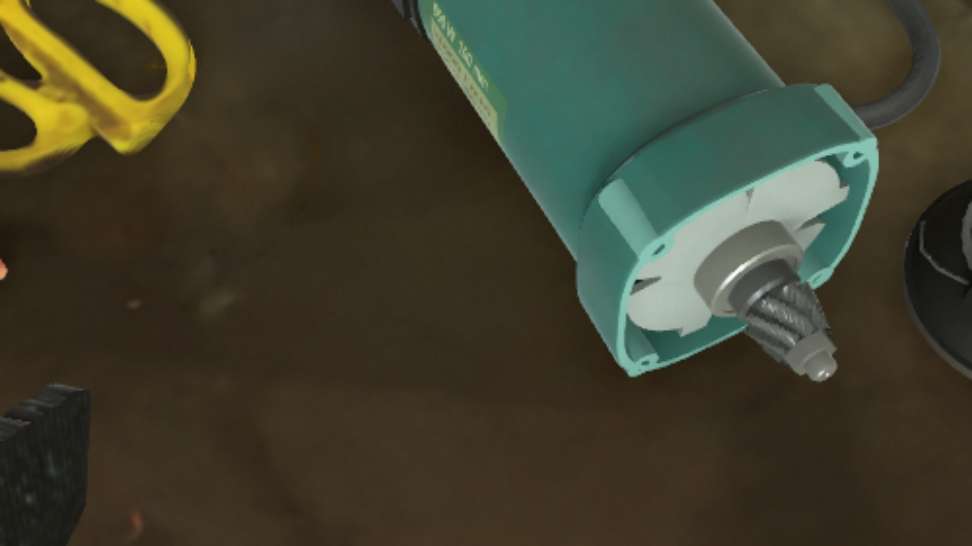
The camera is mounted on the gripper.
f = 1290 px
**Question:** What vertical correction in the tool frame aligns the tool tip with pixel (844, 399)?
(1) up 3.1 inches
(2) down 3.1 inches
**Answer:** (2)

**Question:** Give the lateral move that would center the gripper on the yellow handled scissors.
(1) right 5.6 inches
(2) left 5.6 inches
**Answer:** (2)

**Question:** Which side of the fingers is pixel (844, 399) on, and how far over?
(1) left 3.0 inches
(2) right 3.0 inches
**Answer:** (2)

